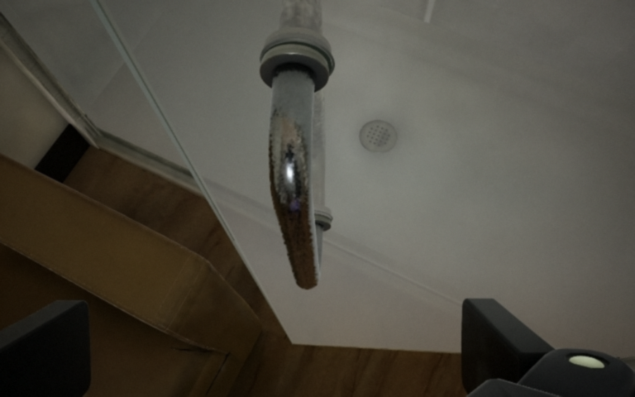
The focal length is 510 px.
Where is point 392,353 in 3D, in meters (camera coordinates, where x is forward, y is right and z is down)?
(1.298, 0.191, 0.396)

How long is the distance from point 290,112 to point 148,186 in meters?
1.368

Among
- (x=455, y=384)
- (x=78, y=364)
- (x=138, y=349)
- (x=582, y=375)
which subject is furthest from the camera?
(x=455, y=384)

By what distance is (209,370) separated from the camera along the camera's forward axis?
905 millimetres

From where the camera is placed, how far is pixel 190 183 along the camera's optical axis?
1.439m

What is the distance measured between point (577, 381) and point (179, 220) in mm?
1445

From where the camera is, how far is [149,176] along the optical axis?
150.1 centimetres

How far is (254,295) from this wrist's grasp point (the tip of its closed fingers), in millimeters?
1260

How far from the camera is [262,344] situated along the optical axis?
1.313m

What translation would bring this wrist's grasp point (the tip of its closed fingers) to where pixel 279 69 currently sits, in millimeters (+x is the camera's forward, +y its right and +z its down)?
(87, -7, -89)

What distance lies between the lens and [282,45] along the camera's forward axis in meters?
0.216

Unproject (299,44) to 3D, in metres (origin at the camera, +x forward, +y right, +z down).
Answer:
(0.217, -0.008, -0.066)

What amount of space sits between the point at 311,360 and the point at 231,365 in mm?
301

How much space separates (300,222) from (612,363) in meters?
0.172

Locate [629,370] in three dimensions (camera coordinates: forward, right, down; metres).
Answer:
(0.071, 0.044, 0.024)

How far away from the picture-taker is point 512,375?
0.086 metres

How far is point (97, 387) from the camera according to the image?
2.676 ft

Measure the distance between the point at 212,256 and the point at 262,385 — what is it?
1.206 ft

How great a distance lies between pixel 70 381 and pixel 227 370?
98.9cm

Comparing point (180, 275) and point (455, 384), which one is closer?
point (180, 275)

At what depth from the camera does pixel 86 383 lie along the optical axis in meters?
0.116

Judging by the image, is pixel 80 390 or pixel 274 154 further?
pixel 274 154

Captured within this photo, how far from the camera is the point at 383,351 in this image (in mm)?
1300

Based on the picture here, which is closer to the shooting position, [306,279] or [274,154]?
[274,154]

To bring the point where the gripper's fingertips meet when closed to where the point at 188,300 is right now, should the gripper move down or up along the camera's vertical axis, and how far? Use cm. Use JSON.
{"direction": "down", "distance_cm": 9.7}

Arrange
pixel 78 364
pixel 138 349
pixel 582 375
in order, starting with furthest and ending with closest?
pixel 138 349, pixel 78 364, pixel 582 375

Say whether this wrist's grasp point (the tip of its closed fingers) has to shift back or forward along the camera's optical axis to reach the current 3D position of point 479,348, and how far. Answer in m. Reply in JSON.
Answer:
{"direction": "back", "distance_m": 0.027}
